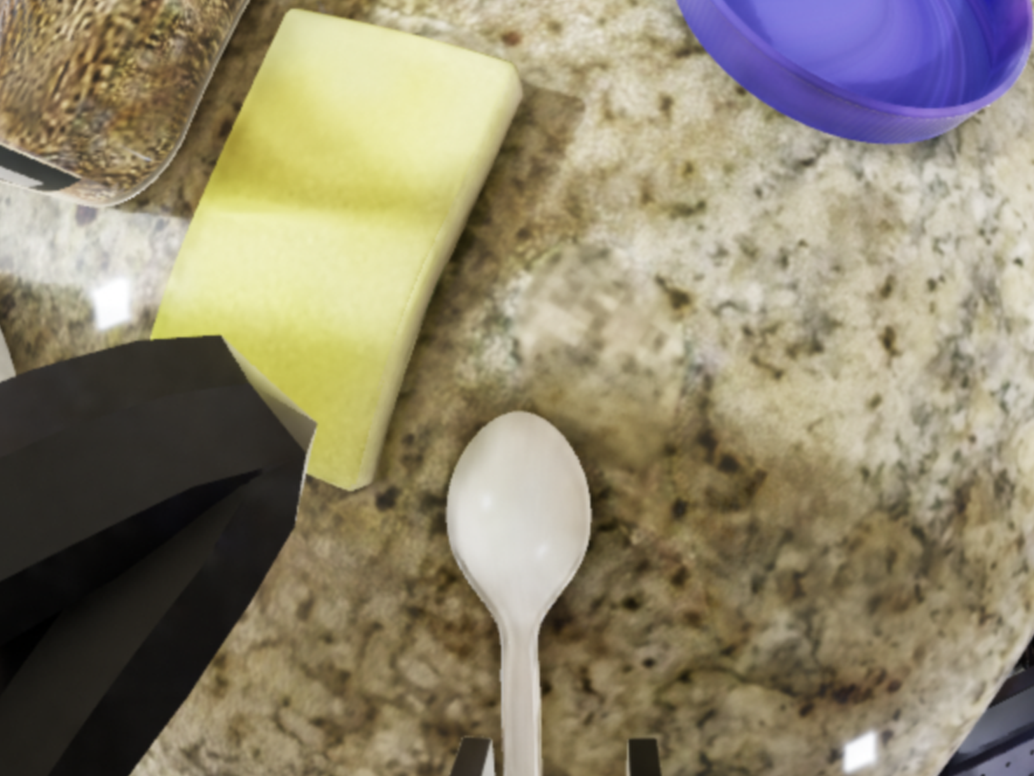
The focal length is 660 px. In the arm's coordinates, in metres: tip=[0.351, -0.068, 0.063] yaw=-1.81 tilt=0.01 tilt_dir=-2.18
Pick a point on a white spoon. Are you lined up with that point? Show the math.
White spoon: at (505, 528)
Going straight down, the gripper lands at: (562, 720)
Error right in the image: about -0.013 m
Error up in the image: about 0.059 m
Image right, in the arm's axes = (cos(yaw), sin(yaw)) = (cos(-1.81), sin(-1.81)) = (-0.237, -0.972)
Image up, in the arm's axes = (-sin(yaw), cos(yaw)) = (0.972, -0.237)
Move = error right * image right + error up * image up = -0.013 * (-0.237, -0.972) + 0.059 * (0.972, -0.237) = (0.060, -0.001) m
New position = tip + move = (0.351, -0.068) + (0.060, -0.001) = (0.411, -0.069) m
Distance to move = sqrt(0.060^2 + (-0.001)^2) = 0.060 m
Lined up (within 0.02 m)? 0.060 >= 0.02, so no
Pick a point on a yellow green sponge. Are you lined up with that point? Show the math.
Yellow green sponge: at (323, 249)
Going straight down, the gripper lands at: (562, 720)
Error right in the image: about -0.058 m
Error up in the image: about 0.127 m
Image right, in the arm's axes = (cos(yaw), sin(yaw)) = (cos(-1.81), sin(-1.81)) = (-0.237, -0.972)
Image up, in the arm's axes = (-sin(yaw), cos(yaw)) = (0.972, -0.237)
Move = error right * image right + error up * image up = -0.058 * (-0.237, -0.972) + 0.127 * (0.972, -0.237) = (0.137, 0.026) m
New position = tip + move = (0.351, -0.068) + (0.137, 0.026) = (0.488, -0.042) m
Distance to move = sqrt(0.137^2 + 0.026^2) = 0.139 m
Lined up (within 0.02 m)? 0.139 >= 0.02, so no
